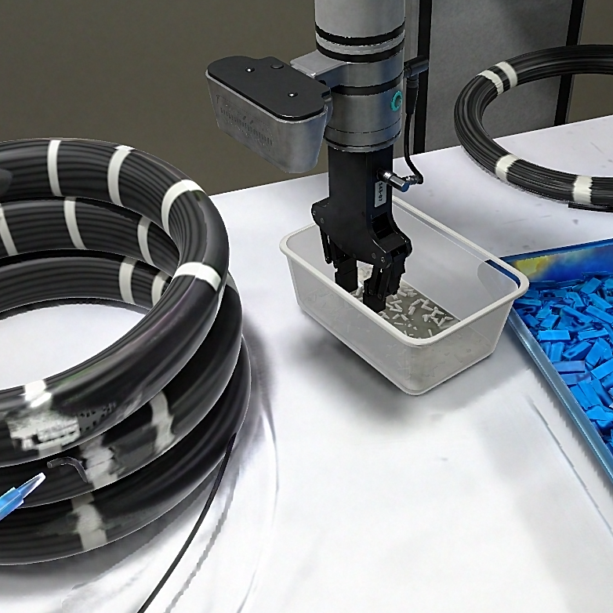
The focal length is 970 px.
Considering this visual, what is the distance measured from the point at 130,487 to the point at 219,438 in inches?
2.98

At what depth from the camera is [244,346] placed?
73.3 centimetres

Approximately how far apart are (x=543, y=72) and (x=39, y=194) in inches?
23.94

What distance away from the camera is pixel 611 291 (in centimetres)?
81.4

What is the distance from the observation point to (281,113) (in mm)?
559

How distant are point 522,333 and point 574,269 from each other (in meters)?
0.121

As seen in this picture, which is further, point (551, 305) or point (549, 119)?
point (549, 119)

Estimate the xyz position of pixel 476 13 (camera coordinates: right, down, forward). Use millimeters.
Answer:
(197, -338, 1138)

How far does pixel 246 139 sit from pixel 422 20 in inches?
23.14

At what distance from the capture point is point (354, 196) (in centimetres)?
69.4

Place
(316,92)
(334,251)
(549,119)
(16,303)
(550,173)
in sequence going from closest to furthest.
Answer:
(316,92), (334,251), (16,303), (550,173), (549,119)

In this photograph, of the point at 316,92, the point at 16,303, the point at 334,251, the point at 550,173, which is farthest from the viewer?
the point at 550,173

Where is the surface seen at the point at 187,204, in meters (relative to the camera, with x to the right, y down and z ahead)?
(-0.085, -0.073, 0.693)

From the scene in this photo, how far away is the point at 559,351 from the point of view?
74.3 cm

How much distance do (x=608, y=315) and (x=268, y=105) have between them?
1.173 ft

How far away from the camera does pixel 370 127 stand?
64.4 centimetres

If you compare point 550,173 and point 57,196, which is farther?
point 550,173

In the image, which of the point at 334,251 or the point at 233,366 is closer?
the point at 233,366

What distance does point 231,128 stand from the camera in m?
0.615

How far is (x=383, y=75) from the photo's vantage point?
62.4 centimetres

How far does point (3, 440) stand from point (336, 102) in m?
0.298

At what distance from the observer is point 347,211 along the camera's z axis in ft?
2.327

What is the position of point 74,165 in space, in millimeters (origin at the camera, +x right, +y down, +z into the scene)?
(-183, -111, 763)
